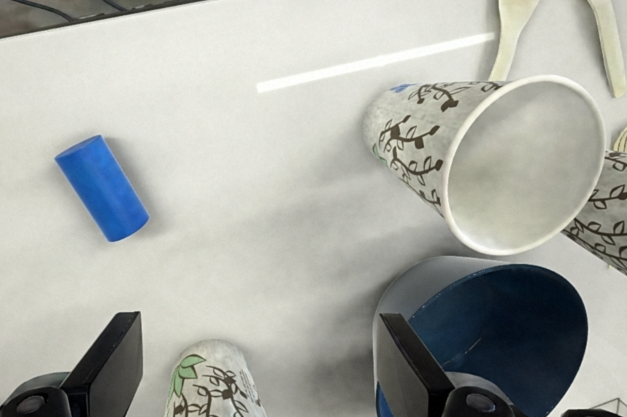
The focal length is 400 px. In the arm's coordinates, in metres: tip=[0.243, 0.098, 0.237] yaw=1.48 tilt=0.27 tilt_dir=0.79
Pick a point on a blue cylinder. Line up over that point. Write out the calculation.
Blue cylinder: pixel (104, 185)
Going straight down, the gripper lands at: (216, 177)
Gap right in the image ≈ -0.068 m
Gap up in the image ≈ 0.010 m
Image right, in the arm's axes = (cos(yaw), sin(yaw)) = (cos(1.48), sin(1.48)) = (0.091, 0.996)
Image up, in the arm's axes = (-sin(yaw), cos(yaw)) = (-0.996, 0.091)
Move = gap right · image right + gap up · image up = -0.068 · (0.091, 0.996) + 0.010 · (-0.996, 0.091) = (-0.016, -0.067) m
New position = tip + move = (0.243, 0.098) + (-0.016, -0.067) = (0.227, 0.031) m
Distance to move = √((-0.016)² + (-0.067)²) = 0.069 m
Lined up already (within 0.02 m)? 0.069 ≥ 0.02, so no
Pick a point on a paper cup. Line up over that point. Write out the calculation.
Paper cup: pixel (507, 194)
Going straight down, the gripper lands at: (216, 177)
Gap right in the image ≈ 0.162 m
Gap up in the image ≈ 0.006 m (measured parallel to the ground, though from here the point appears below the landing spot)
Image right, in the arm's axes = (cos(yaw), sin(yaw)) = (cos(1.48), sin(1.48)) = (0.091, 0.996)
Image up, in the arm's axes = (-sin(yaw), cos(yaw)) = (-0.996, 0.091)
Move = gap right · image right + gap up · image up = 0.162 · (0.091, 0.996) + 0.006 · (-0.996, 0.091) = (0.009, 0.162) m
New position = tip + move = (0.243, 0.098) + (0.009, 0.162) = (0.252, 0.260) m
Distance to move = √(0.009² + 0.162²) = 0.162 m
Lined up already (within 0.02 m)? 0.162 ≥ 0.02, so no
